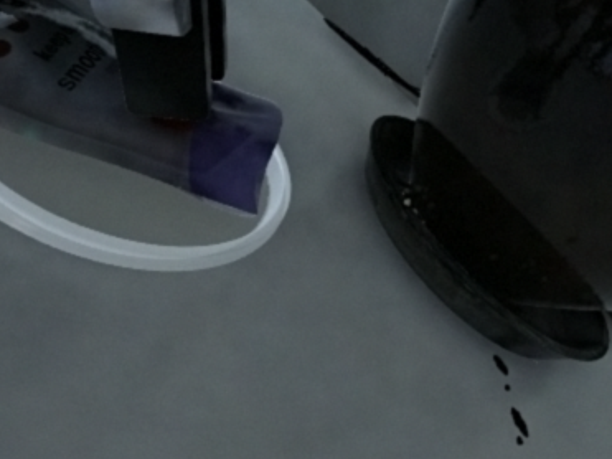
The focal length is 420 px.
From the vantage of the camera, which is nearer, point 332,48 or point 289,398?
point 289,398

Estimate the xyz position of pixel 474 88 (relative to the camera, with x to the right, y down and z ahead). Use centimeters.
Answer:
(7.1, -6.0, 16.4)

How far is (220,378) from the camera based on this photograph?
0.114m

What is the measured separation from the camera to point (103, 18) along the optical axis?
0.282 ft

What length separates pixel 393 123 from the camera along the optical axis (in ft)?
0.877

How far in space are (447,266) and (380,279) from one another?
0.030 meters

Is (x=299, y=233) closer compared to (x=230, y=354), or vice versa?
(x=230, y=354)

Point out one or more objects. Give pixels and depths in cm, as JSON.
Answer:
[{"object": "food sachet", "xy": [68, 89], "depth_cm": 12.3}, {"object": "plant saucer", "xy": [574, 331], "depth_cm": 24.0}]

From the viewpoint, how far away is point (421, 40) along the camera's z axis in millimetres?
441

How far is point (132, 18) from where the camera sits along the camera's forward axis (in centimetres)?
8.5

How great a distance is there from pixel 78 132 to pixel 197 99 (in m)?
0.037

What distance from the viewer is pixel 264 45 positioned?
28.3 cm

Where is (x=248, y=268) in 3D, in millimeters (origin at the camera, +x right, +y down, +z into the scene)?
(-18, 11, 143)

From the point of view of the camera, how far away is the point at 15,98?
0.380 ft

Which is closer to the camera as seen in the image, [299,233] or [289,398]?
[289,398]

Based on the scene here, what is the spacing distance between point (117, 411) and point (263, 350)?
40mm

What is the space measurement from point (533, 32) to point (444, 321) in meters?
0.123

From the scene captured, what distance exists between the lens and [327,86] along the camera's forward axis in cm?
30.1
